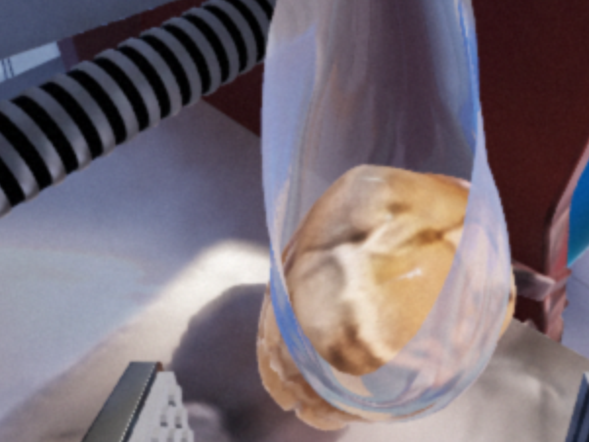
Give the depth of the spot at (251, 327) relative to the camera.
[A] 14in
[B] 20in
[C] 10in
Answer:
A
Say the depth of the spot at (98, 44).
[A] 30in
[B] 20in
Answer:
B
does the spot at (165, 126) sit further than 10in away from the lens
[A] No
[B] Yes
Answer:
B
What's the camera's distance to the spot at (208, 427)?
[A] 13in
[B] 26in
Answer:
A
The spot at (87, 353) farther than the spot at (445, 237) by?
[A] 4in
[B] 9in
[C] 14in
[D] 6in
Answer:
A
